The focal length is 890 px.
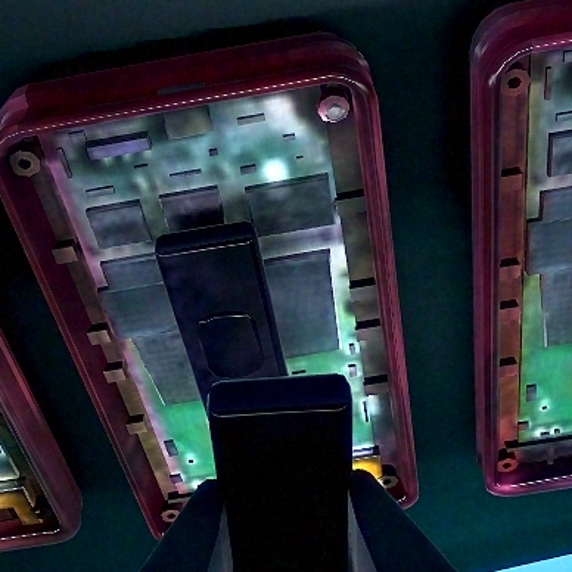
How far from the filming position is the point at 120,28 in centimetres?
13.3

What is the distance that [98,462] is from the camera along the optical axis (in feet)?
0.65

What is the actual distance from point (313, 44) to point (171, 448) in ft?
0.29

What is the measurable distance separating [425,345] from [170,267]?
0.07 m

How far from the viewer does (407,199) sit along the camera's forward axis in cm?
15.7

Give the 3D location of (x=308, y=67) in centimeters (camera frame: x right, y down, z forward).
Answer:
(0.3, -3.1, 12.6)

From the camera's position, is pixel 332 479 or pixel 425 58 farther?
pixel 425 58

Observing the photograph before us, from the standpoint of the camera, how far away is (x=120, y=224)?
0.14 meters

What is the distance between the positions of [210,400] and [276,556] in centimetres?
2.6

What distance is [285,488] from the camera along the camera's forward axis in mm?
104

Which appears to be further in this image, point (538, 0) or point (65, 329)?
point (65, 329)

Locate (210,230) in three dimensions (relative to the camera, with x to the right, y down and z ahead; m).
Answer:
(-0.012, -0.008, 0.137)

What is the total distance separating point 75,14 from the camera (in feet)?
0.43

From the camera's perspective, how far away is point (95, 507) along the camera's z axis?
8.15 inches

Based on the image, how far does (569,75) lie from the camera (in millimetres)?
131

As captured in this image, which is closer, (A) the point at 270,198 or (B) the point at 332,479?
(B) the point at 332,479

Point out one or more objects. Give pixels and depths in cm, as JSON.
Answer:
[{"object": "black block", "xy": [308, 456], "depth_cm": 10.0}]

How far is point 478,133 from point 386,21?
0.02 meters
